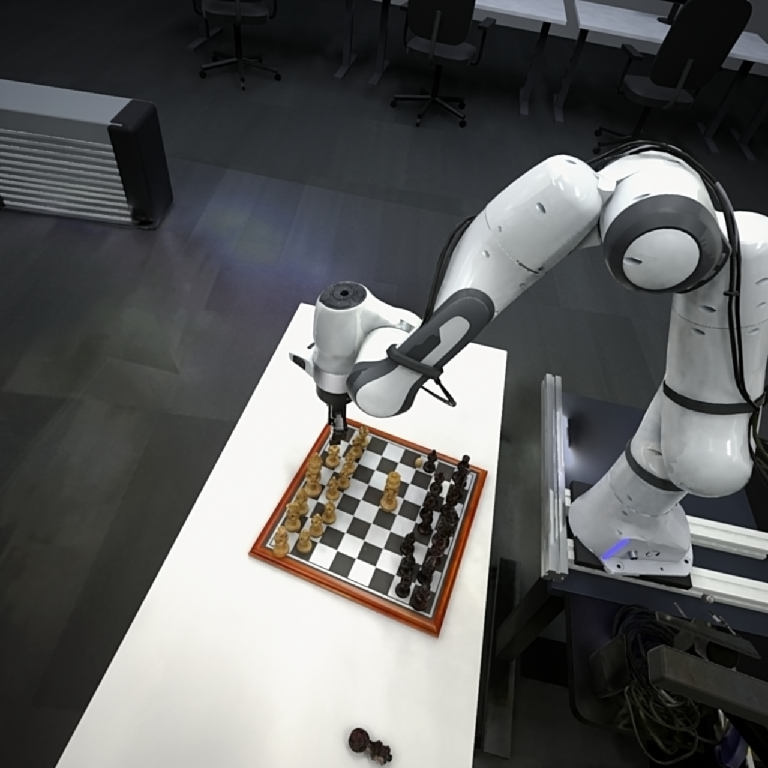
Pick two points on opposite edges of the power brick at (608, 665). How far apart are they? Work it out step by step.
True size ~ 5.9 cm
Edges: (589, 667), (626, 664)
Apparent size = sqrt((626 - 589)**2 + (667 - 664)**2) = 37 px
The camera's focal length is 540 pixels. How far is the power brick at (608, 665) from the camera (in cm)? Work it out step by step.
Depth = focal length * true size / apparent size = 540 * 5.9 / 37 = 86.1 cm
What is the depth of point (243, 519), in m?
1.045
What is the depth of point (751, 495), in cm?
116.1
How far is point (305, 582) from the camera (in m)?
0.977
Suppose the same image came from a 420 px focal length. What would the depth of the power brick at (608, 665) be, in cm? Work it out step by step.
Depth = focal length * true size / apparent size = 420 * 5.9 / 37 = 67.0 cm
